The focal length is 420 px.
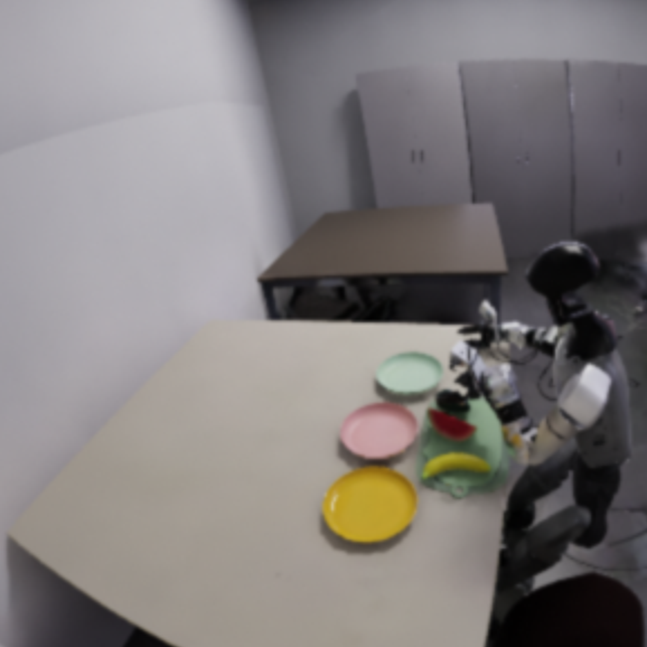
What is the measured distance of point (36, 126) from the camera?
95.2cm

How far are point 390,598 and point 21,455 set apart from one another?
103.6cm

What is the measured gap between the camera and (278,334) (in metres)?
1.56

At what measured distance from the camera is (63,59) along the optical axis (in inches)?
38.72

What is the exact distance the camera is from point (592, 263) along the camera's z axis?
0.62 metres

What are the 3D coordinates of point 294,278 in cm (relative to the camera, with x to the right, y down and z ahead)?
(-14.4, -22.2, 209.1)

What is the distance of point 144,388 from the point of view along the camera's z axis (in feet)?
4.59

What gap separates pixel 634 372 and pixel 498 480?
1878 millimetres

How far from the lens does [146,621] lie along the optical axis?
2.102ft

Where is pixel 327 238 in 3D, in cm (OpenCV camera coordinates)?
(2.8, -51.7, 254.4)

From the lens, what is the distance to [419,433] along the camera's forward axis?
100.0 cm

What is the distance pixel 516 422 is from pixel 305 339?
86.3cm

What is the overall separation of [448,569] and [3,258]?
1289 mm

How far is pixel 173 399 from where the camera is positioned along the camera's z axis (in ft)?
4.29

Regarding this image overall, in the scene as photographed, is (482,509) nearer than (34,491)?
Yes

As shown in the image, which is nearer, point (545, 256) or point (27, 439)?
point (545, 256)

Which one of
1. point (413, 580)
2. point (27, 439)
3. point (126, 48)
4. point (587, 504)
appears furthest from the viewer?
point (126, 48)

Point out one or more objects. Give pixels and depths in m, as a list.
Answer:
- pink plate [395, 426]: 1.032 m
- yellow plate [361, 509]: 0.828 m
- mint green plate [406, 381]: 1.180 m
- dark rounded panel [585, 645]: 0.492 m
